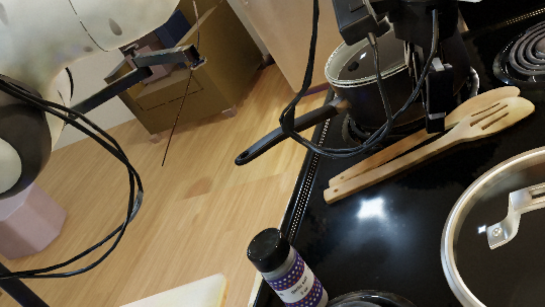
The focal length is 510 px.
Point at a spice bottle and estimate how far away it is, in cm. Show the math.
Pixel: (298, 285)
Edge pixels: (280, 297), (312, 272)
Size in the image = √((312 − 280)² + (297 − 272)²) = 41 px
Physical size ≈ 4.5 cm
Depth = focal length × physical size / size in the image = 510 × 4.5 / 41 = 56.0 cm
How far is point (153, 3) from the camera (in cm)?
47.6
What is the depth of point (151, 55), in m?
1.080
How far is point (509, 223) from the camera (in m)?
0.364
